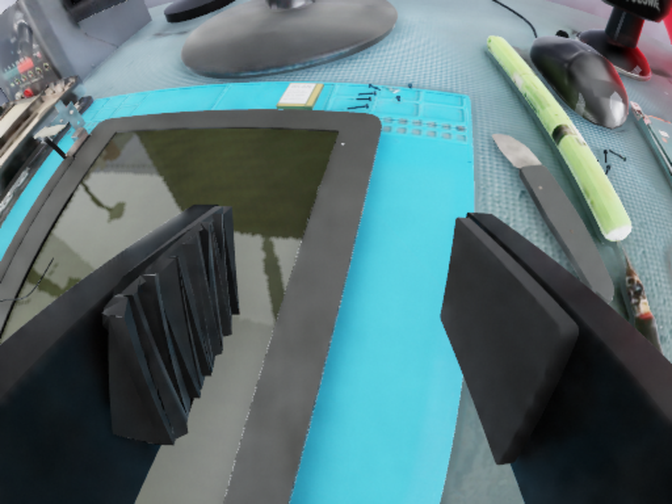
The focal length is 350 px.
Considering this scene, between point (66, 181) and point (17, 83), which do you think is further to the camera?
point (17, 83)

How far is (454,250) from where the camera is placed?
0.076 m

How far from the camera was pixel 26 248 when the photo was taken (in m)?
0.176

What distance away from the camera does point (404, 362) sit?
13.1cm

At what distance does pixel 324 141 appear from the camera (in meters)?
0.189

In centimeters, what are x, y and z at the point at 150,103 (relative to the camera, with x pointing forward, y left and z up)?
(25.9, 16.4, 13.1)

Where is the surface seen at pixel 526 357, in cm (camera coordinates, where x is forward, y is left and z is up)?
(4.1, -2.6, -1.4)

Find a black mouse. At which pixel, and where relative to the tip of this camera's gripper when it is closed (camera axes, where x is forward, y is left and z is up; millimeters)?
(607, 100), offset (105, -199, 116)

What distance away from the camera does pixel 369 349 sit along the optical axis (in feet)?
0.445

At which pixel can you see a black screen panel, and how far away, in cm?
[278, 378], 12.4 cm

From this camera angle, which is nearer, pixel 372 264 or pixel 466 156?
pixel 372 264

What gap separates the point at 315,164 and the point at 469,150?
8.8 cm

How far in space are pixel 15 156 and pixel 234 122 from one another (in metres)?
0.236

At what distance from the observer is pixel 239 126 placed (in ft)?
0.668

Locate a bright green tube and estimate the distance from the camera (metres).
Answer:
[600,196], 0.146 metres

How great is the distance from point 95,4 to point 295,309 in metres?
0.410

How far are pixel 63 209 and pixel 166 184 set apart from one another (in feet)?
0.297

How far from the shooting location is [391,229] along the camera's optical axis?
0.164 meters

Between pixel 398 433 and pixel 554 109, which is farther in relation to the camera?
pixel 554 109

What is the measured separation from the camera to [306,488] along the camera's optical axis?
4.30 inches
